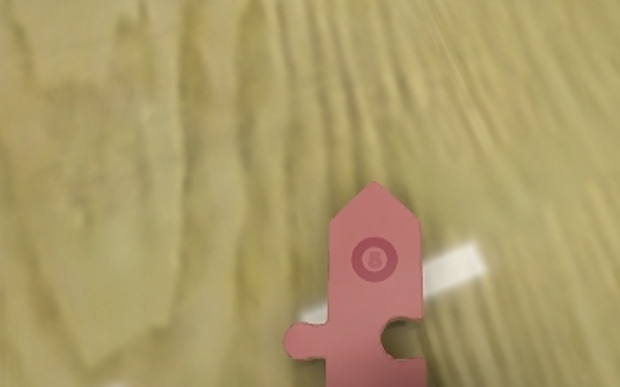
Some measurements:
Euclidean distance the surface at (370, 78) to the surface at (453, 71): 0.9 inches
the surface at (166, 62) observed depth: 5.3 inches
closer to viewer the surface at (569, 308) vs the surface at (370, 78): the surface at (569, 308)
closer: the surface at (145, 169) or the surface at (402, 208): the surface at (402, 208)
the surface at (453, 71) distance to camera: 4.8 inches
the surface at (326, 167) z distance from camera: 4.6 inches
